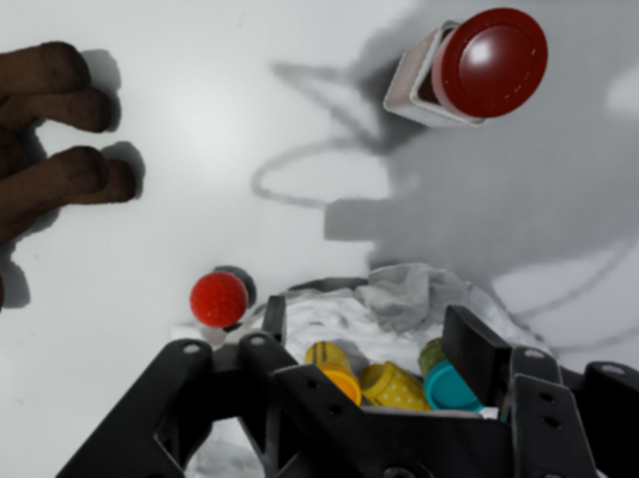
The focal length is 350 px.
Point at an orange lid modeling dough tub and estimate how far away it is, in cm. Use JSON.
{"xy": [329, 349], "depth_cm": 29.4}
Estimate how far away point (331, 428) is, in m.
0.066
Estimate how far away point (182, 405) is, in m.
0.099
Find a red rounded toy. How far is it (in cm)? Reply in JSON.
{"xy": [223, 309], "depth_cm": 26.5}
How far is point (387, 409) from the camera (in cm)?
8.3
